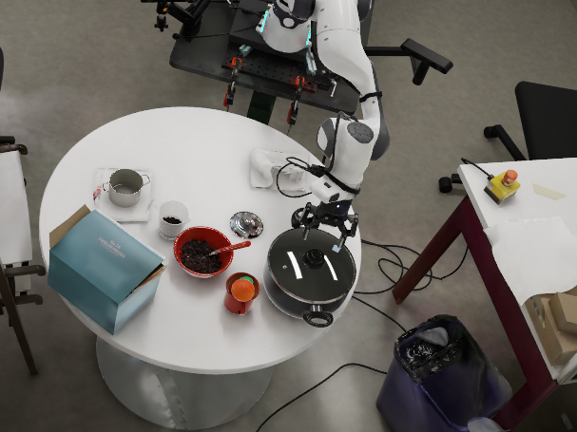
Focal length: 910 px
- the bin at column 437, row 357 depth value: 2.96 m
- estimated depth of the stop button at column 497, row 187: 2.85 m
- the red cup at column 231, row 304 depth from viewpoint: 2.39 m
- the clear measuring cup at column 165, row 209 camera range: 2.51 m
